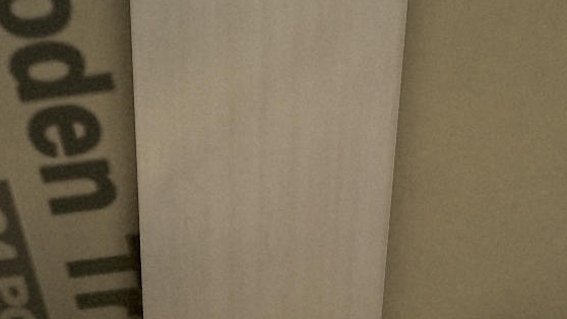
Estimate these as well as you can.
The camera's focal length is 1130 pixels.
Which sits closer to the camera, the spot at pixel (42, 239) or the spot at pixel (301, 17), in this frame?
The spot at pixel (301, 17)
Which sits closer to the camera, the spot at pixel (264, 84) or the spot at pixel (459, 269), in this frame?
The spot at pixel (264, 84)
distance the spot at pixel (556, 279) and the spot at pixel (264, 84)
51 millimetres
